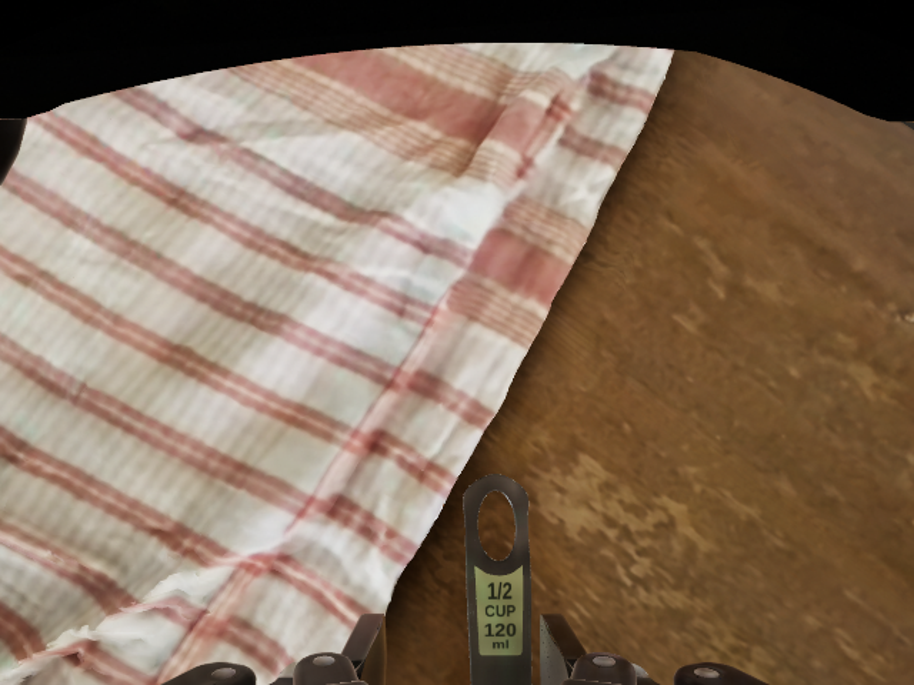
**Question:** Does the end effector need a leftward or rightward shift to align with the black measuring cup at (x=499, y=622)? Tell me briefly.
**Answer:** Right.

**Question:** Check: pixel (x=864, y=445) lies to the left of the end effector? Answer yes or no.
**Answer:** no

**Question:** sideways move needed to align with pixel (x=571, y=49)? Use inches. Tell me briefly.
**Answer:** Approximately 1.9 in to the right.

**Question:** Is the tool tip left of pixel (x=322, y=460)? Answer yes or no.
**Answer:** no

